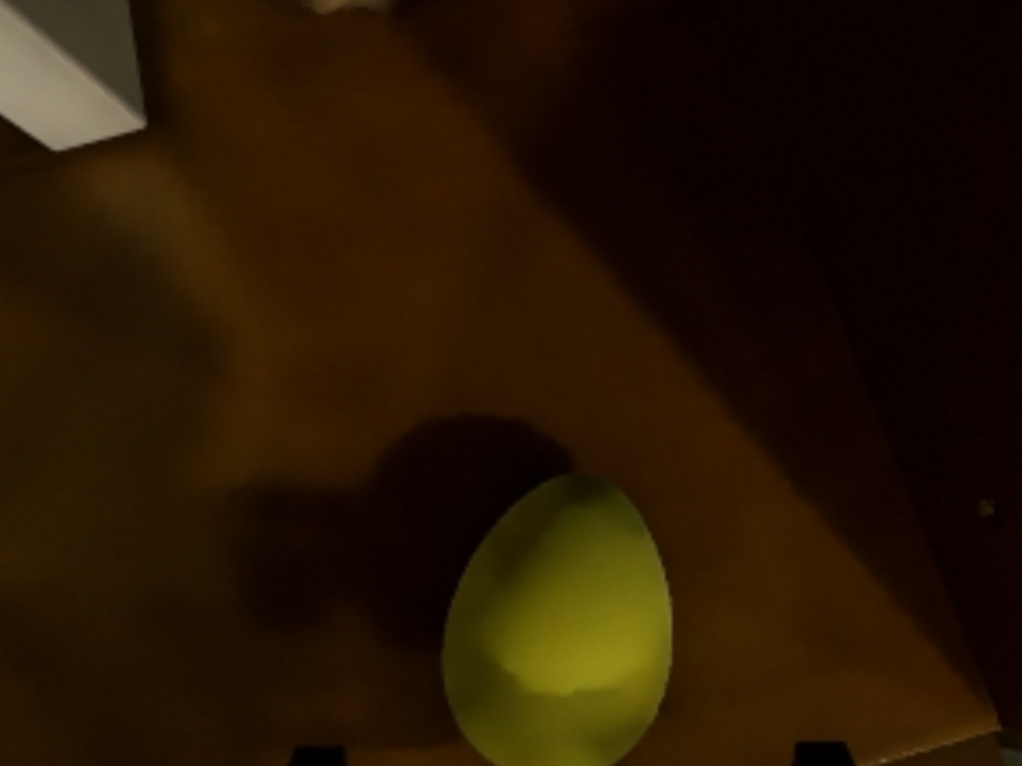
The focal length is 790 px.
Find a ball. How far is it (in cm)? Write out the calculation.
Position in the image: (561, 655)
Endpoints: (444, 627), (672, 627)
Apparent span = 672 − 444 = 228 px
True span ≈ 3.5 cm
Depth = focal length × true span / apparent span = 790 × 3.5 / 228 = 12.1 cm
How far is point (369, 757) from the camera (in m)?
0.144
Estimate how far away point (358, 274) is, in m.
0.170
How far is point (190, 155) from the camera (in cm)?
17.7
